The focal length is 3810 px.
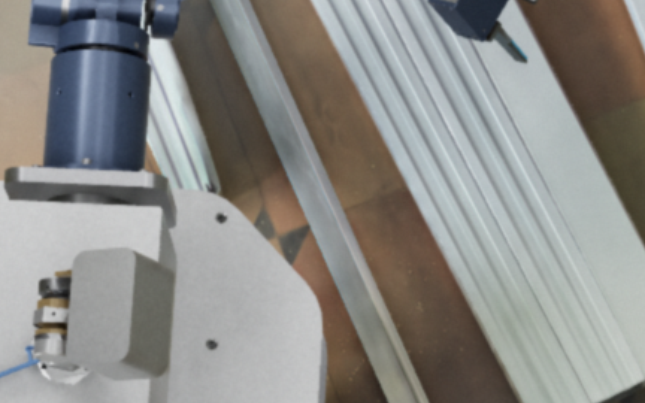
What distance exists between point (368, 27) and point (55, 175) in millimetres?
869

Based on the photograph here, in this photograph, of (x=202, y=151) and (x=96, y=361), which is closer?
(x=96, y=361)

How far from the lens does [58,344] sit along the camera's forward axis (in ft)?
11.610

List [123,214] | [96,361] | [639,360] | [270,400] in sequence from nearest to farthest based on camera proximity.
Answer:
[96,361] < [123,214] < [270,400] < [639,360]

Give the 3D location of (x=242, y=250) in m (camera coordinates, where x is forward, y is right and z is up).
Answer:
(4.083, -0.086, -0.052)

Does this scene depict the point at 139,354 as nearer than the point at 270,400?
Yes

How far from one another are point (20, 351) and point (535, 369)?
2.999 feet

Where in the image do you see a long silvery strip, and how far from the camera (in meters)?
(353, 261), 4.460 meters

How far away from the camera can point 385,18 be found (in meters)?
4.531

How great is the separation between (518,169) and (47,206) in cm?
91.3

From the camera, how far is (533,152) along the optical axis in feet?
14.702

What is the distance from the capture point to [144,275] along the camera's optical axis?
138.01 inches

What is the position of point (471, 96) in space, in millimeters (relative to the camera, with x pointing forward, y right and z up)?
(4503, 176, 124)

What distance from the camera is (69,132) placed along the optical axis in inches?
149.18

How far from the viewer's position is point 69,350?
350.4 cm

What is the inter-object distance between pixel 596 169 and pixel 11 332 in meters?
1.017

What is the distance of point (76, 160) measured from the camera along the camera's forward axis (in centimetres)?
377.8

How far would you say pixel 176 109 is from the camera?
14.781 ft
